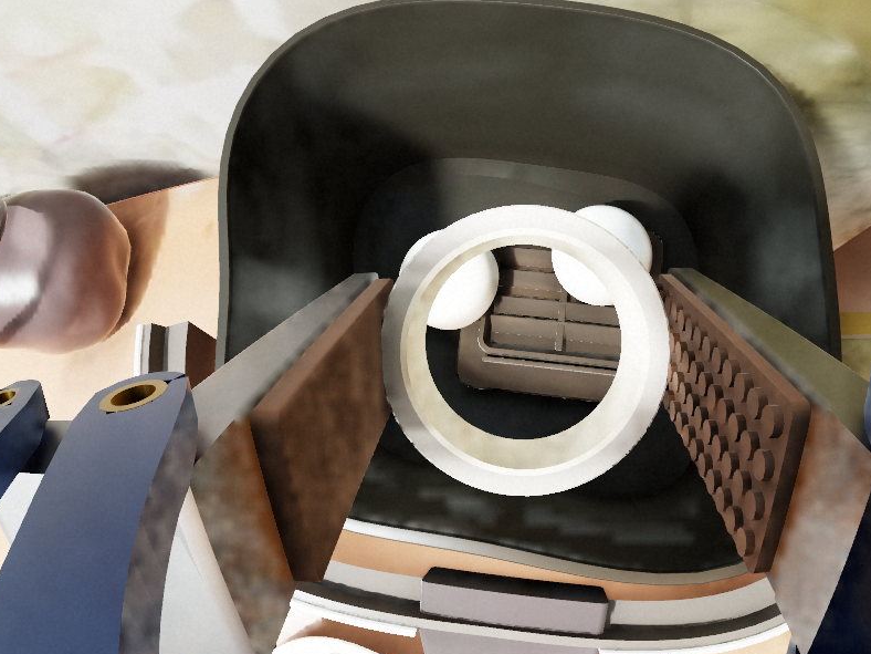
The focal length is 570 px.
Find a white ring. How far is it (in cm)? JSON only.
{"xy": [402, 322], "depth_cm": 8.6}
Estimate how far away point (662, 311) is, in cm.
8.6
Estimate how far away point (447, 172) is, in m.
0.235
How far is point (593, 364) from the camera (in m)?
0.220
